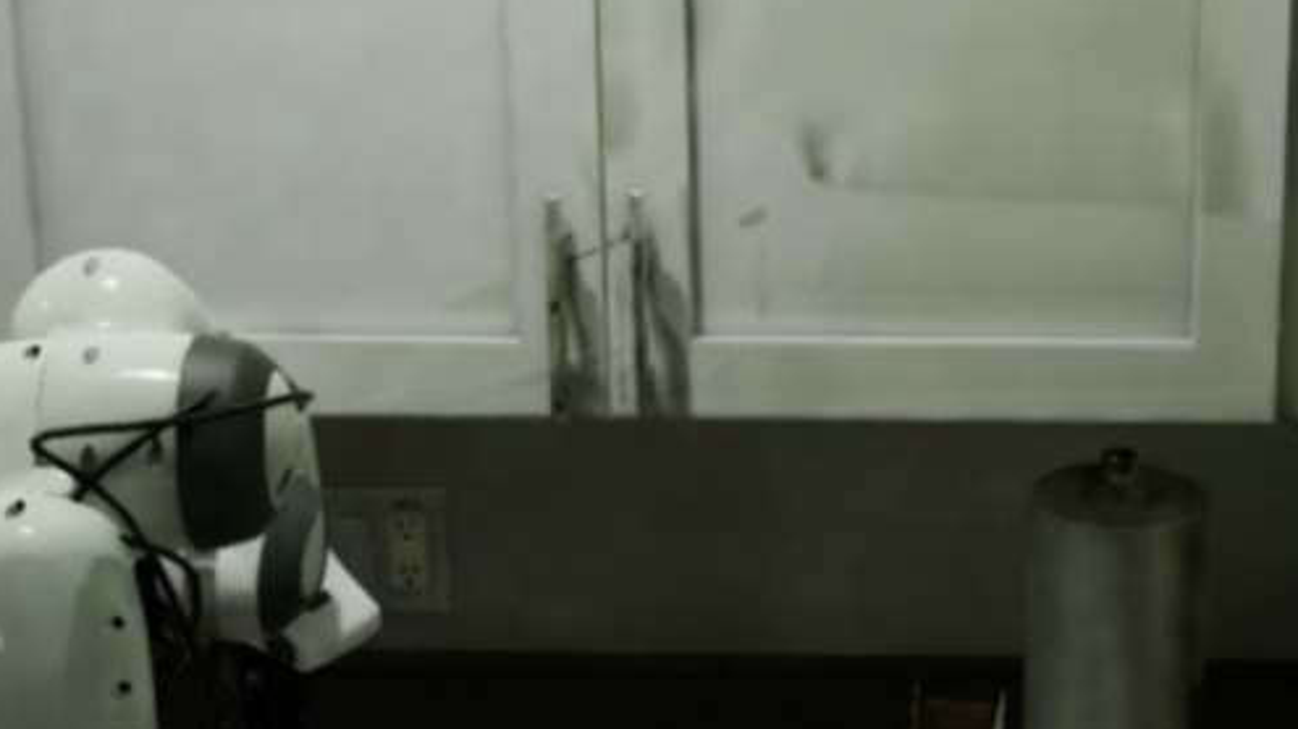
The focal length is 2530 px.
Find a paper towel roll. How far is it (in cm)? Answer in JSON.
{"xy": [1128, 690], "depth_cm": 190.8}
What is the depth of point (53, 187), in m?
1.709
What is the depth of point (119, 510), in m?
1.122
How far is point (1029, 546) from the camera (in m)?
1.940
